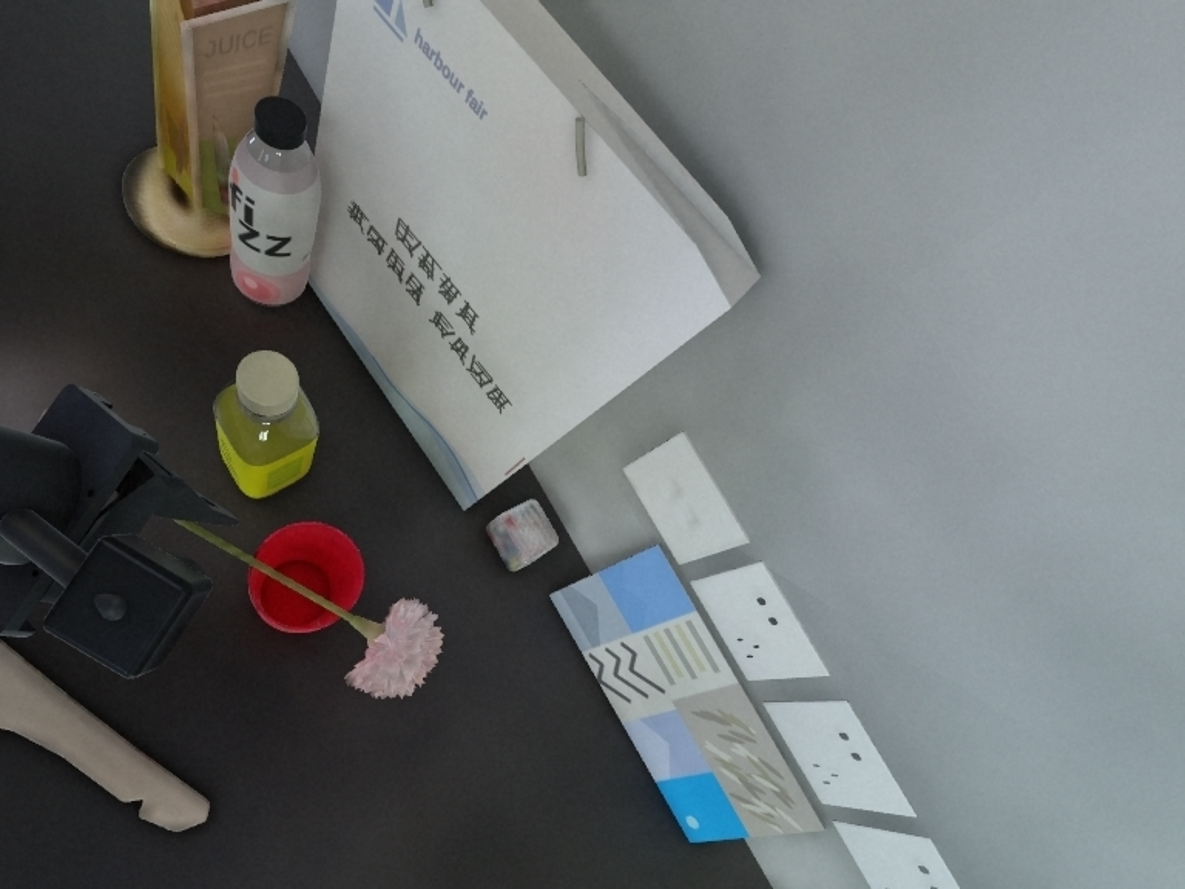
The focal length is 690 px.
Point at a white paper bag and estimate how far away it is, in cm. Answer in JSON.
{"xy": [502, 155], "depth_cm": 37.1}
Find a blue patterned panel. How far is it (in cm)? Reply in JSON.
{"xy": [671, 692], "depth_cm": 57.0}
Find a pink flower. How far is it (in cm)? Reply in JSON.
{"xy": [415, 652], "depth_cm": 45.0}
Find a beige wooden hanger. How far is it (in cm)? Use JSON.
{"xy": [47, 712], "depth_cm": 44.1}
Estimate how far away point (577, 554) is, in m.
0.65
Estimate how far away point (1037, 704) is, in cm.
34.7
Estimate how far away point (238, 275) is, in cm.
55.7
